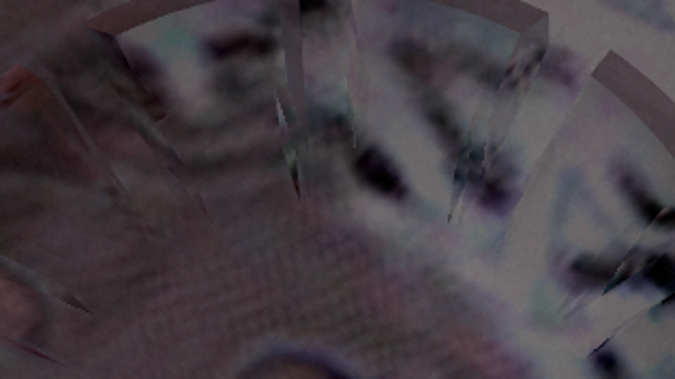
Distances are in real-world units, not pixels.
What's the distance between pixel <622, 95> and pixel <626, 268>?
=> approx. 18 millimeters
Along the viewing direction, how far away is pixel <592, 330>?
=> approx. 113 millimeters
Estimate, in the real 3D scene, the distance from pixel <172, 296> to pixel <136, 367>.
=> approx. 8 millimeters
Need depth of pixel <136, 367> from the camera.
=> approx. 108 millimeters
distance camera pixel <626, 268>
=> approx. 113 millimeters
Give me the depth of pixel <172, 296>.
=> approx. 107 millimeters
